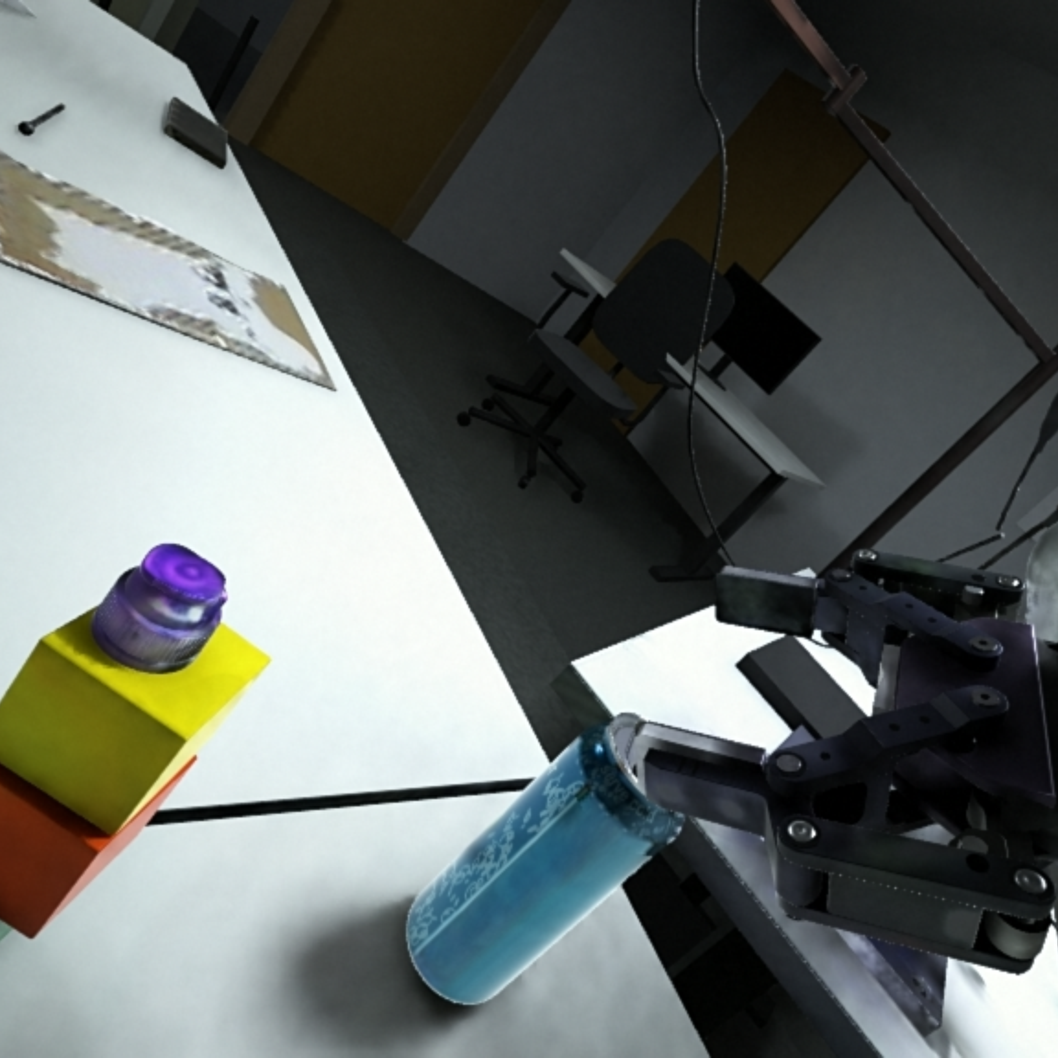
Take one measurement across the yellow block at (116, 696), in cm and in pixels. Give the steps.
Real size ≈ 6.3 cm
Endpoints: (38, 641), (196, 753)
Size in the image = √((196 − 38)² + (753 − 641)²) = 194 px
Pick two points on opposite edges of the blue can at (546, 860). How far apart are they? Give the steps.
Real size ≈ 6.3 cm
Endpoints: (500, 813), (594, 908)
Size in the image = √((594 − 500)² + (908 − 813)²) = 134 px
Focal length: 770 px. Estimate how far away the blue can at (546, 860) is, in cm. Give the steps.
Depth = focal length × real size ÷ size in the image = 770 × 6.3 ÷ 134 = 36.2 cm
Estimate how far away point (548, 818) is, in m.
0.351
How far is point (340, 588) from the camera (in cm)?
57.5
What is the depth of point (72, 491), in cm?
46.8
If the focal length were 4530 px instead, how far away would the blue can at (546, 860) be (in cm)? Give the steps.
Depth = focal length × real size ÷ size in the image = 4530 × 6.3 ÷ 134 = 213.0 cm
